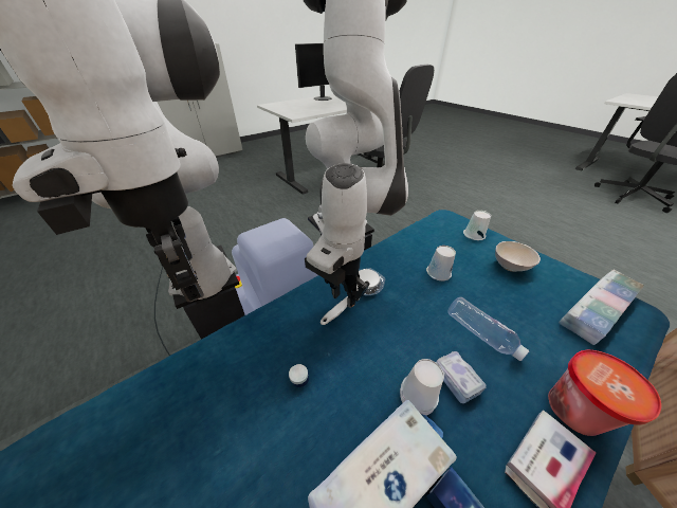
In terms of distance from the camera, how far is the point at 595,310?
2.177 feet

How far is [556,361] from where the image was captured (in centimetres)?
61.1

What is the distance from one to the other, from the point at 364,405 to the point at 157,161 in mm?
533

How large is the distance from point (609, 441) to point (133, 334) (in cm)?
195.5

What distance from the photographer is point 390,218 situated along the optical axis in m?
2.46

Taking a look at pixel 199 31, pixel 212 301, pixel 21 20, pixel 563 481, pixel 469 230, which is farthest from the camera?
pixel 469 230

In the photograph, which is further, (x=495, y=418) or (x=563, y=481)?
(x=495, y=418)

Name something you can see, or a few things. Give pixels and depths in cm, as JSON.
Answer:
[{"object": "white paper cup", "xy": [426, 372], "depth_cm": 49.3}, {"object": "red bucket", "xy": [587, 415], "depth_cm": 46.6}, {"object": "long multicoloured tissue pack", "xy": [604, 297], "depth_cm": 69.5}, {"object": "white tissue pack", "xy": [397, 463], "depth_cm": 39.2}]

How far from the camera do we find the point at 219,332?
26.28 inches

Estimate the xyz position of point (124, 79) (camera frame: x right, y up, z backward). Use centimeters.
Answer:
(-17.8, 14.5, -22.5)

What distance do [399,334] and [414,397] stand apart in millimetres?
174

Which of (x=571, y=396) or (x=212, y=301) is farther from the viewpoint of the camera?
(x=212, y=301)

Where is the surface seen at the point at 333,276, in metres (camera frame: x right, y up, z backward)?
(-0.009, -0.045, -0.531)

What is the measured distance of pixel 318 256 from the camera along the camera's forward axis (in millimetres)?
533

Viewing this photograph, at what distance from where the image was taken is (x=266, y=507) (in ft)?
1.39

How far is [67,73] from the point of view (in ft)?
0.66

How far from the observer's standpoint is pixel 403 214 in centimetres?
251.6

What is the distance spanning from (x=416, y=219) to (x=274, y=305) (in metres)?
1.98
